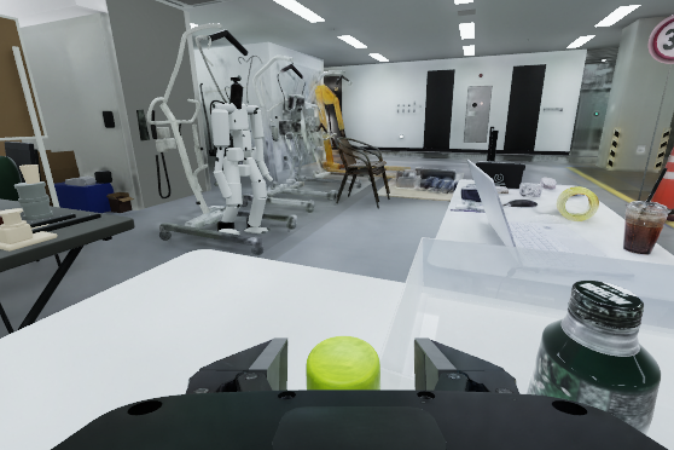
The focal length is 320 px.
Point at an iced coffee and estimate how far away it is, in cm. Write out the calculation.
Pixel: (643, 219)
Edge pixels: (645, 255), (648, 202)
Apparent span = sqrt((648 - 645)^2 + (255 - 202)^2) = 53 px
Physical span: about 14.1 cm
Depth = focal length * physical span / apparent span = 320 * 14.1 / 53 = 85.1 cm
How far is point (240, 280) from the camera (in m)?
0.515
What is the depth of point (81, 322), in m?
0.409
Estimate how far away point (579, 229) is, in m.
1.044
